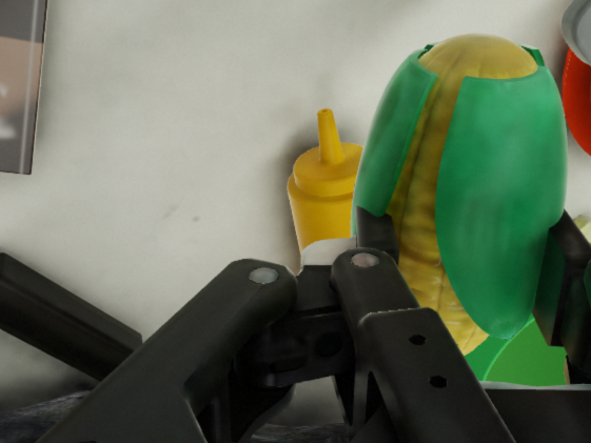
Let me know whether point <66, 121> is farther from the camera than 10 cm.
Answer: yes
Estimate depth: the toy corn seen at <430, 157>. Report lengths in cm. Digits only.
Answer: 13.8
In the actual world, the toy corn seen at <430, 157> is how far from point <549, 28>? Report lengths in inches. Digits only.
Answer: 6.0
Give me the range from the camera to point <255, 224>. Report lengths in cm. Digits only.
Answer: 27.2
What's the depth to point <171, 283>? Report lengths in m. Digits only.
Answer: 0.276
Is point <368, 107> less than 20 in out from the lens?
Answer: yes
